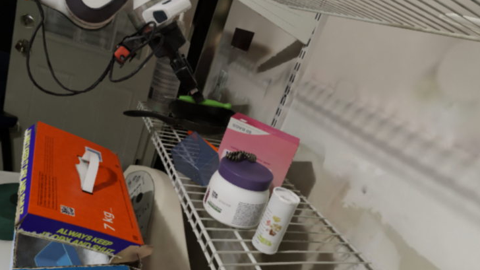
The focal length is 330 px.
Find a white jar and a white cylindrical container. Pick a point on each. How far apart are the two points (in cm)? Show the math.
White jar: pixel (235, 213), depth: about 51.1 cm
White cylindrical container: pixel (263, 240), depth: about 48.5 cm
Difference across the image: about 5.2 cm
Depth difference = 51.1 - 48.5 = 2.6 cm
Total distance = sqrt(difference across the image^2 + depth difference^2) = sqrt(5.2^2 + 2.6^2) = 5.8 cm
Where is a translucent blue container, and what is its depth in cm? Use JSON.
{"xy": [191, 158], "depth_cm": 58.8}
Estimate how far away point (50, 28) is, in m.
1.850
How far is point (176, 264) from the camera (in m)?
0.732
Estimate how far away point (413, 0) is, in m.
0.618
